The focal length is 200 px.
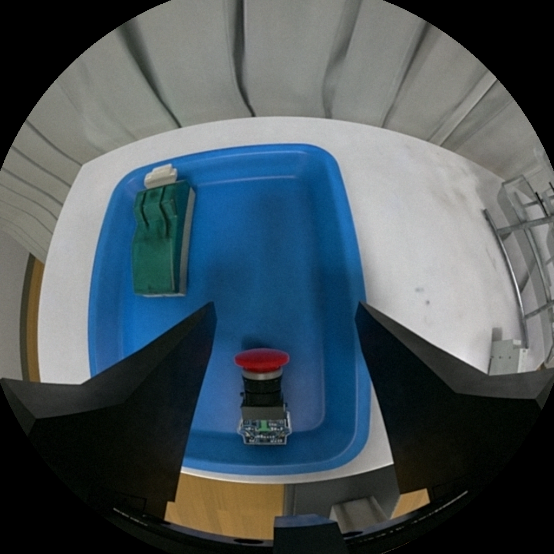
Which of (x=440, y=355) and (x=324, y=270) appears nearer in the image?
(x=440, y=355)

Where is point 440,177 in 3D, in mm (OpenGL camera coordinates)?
(239, 146, -207)

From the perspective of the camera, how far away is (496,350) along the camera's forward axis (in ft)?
0.453

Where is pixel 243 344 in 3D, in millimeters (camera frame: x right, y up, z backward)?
(-27, -55, -157)

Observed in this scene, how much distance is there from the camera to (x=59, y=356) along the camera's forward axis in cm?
14.7

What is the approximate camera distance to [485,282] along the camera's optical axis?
17.0 cm

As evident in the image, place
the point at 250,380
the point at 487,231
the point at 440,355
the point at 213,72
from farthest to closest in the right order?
the point at 487,231 > the point at 213,72 > the point at 250,380 > the point at 440,355

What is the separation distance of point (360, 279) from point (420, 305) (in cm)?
8.6

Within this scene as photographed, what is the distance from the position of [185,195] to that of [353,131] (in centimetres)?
23.6

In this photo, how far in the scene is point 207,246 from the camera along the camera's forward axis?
0.177 metres

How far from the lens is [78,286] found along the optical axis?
170 millimetres

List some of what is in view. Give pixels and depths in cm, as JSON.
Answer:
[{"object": "silver mesh rack", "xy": [500, 242], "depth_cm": 17.6}]

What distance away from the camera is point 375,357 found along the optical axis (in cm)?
6.6

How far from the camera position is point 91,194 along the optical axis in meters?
0.204

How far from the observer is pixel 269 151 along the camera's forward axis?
0.576 feet

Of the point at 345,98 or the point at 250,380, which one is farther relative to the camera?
the point at 345,98

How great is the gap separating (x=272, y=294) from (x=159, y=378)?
0.127 metres

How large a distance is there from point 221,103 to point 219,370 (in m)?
0.353
